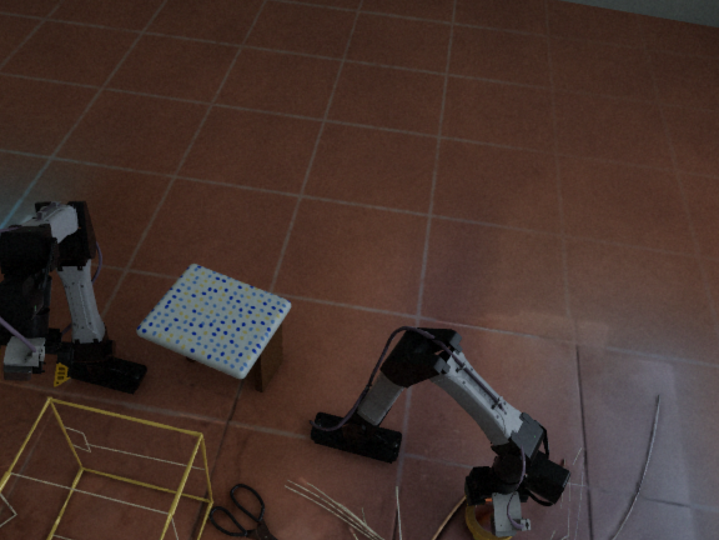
[INFO] the patterned seat cushion at 234,309 camera depth (meters): 1.47
[INFO] camera-to-point 270,298 distance (meters): 1.50
[INFO] dist point 196,290 to point 159,319 (meters): 0.11
[INFO] camera depth of point 234,344 (meters): 1.41
[INFO] point 196,290 range from camera (meters): 1.50
